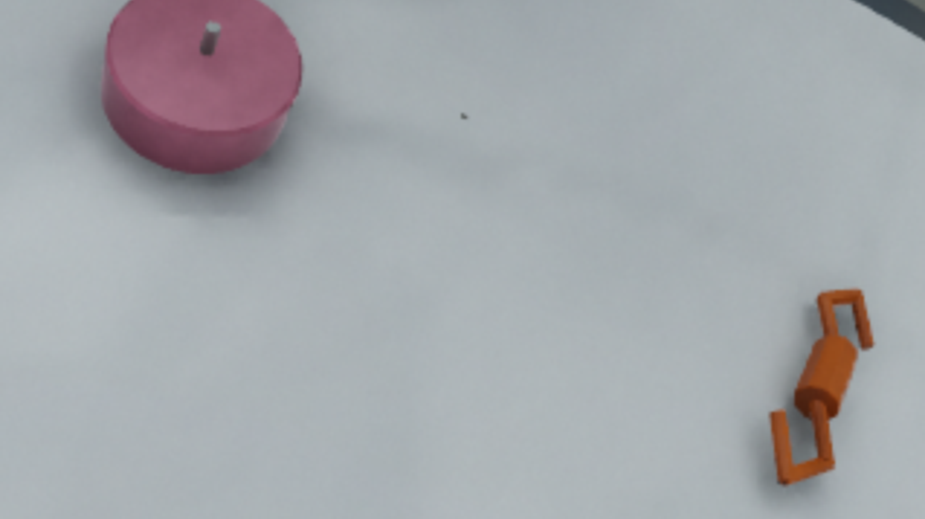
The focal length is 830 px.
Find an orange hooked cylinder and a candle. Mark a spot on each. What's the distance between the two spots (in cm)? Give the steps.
Orange hooked cylinder: pixel (822, 407), depth: about 16.3 cm
Candle: pixel (163, 97), depth: about 13.5 cm
Difference across the image: about 14.8 cm
Depth difference = 16.3 - 13.5 = 2.8 cm
Total distance = sqrt(difference across the image^2 + depth difference^2) = sqrt(14.8^2 + 2.8^2) = 15.1 cm
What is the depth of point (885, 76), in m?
0.267
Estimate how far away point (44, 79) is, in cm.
14.4
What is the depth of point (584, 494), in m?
0.141
